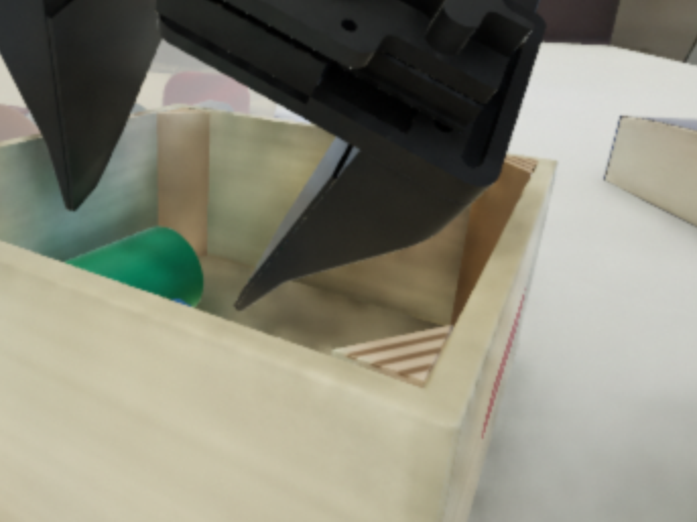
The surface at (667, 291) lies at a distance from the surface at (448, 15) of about 0.21m.
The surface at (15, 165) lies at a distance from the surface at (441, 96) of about 0.12m.
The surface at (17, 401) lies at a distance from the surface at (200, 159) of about 0.13m.
